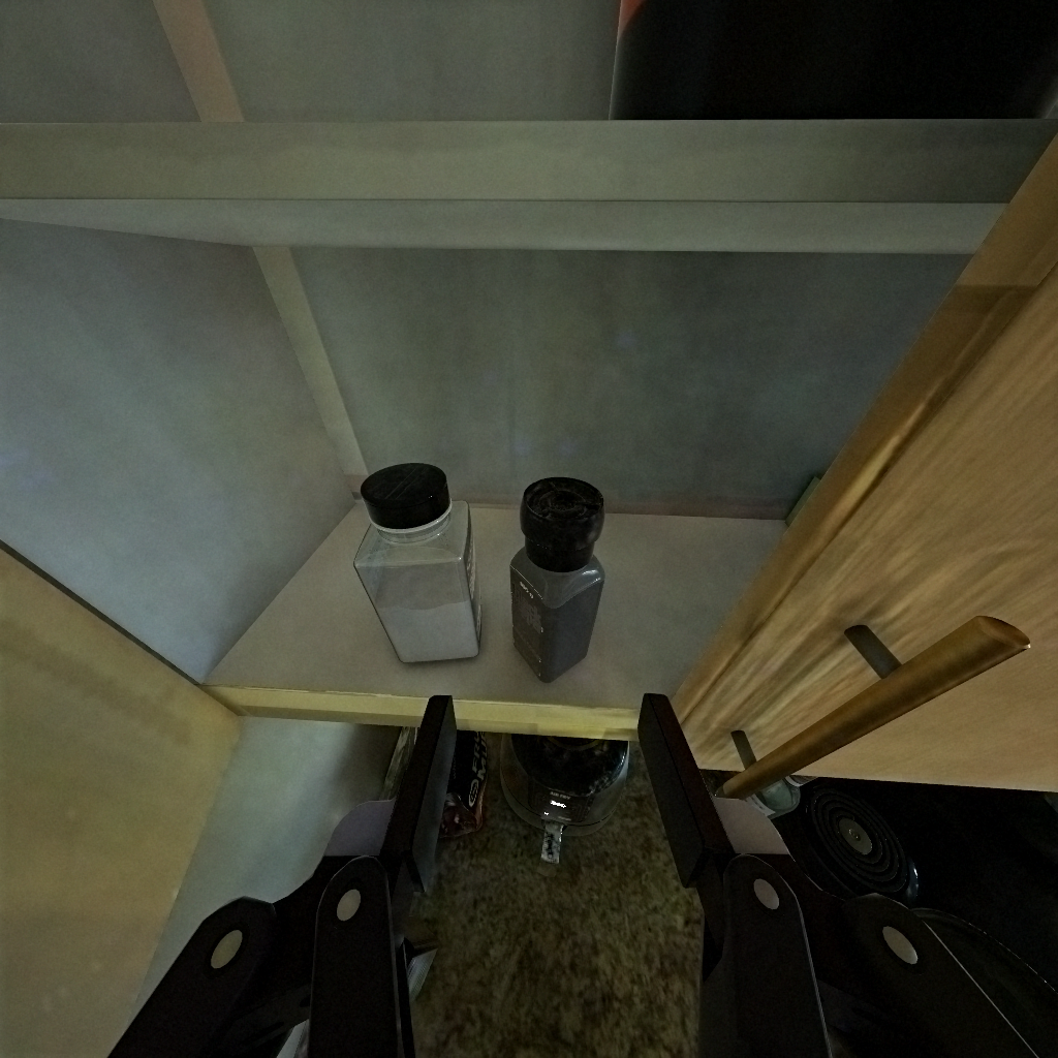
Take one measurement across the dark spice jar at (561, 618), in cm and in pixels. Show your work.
Real size ≈ 6.7 cm
Opposite edges: (511, 612), (595, 622)
Size in pixels = √((595 − 511)² + (622 − 612)²) = 85 px
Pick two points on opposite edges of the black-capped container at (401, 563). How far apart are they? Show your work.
Real size ≈ 8.4 cm
Opposite edges: (365, 590), (478, 576)
Size in pixels = √((478 − 365)² + (590 − 576)²) = 114 px
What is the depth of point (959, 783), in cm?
26.9
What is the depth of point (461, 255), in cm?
29.3
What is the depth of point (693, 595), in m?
0.35
